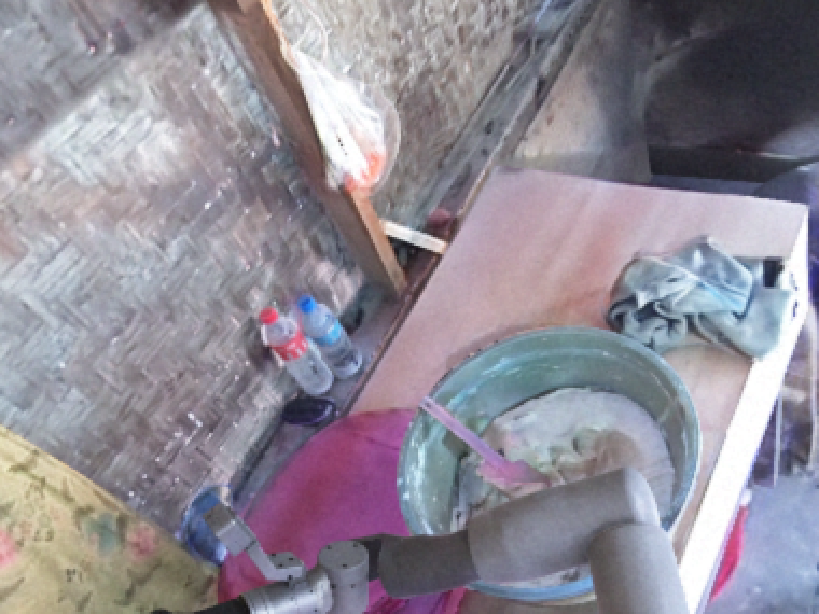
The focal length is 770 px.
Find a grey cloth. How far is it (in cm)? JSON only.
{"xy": [656, 309], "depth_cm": 125.6}
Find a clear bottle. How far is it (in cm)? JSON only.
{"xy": [307, 358], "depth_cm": 150.2}
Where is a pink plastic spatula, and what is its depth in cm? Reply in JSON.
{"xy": [511, 487], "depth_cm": 117.2}
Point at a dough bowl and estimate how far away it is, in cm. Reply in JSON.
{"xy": [496, 378], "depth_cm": 122.0}
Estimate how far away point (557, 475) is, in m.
1.18
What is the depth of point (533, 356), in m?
1.21
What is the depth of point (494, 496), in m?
1.20
